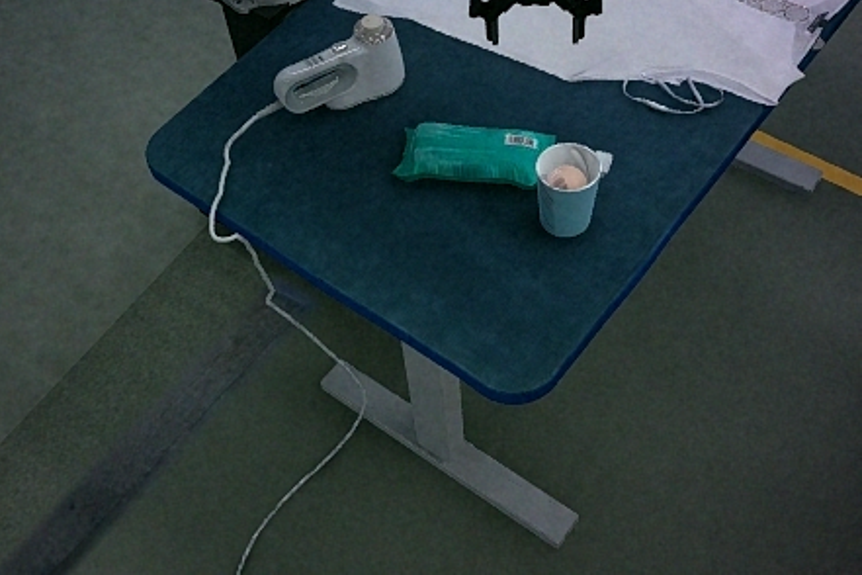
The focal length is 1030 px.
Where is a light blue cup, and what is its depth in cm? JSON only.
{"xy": [554, 210], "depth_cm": 125.0}
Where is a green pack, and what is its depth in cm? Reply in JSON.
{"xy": [485, 145], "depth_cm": 135.2}
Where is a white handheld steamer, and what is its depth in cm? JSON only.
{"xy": [350, 81], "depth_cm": 145.4}
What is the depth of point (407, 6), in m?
1.588
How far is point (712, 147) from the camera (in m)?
1.355
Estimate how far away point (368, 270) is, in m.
1.301
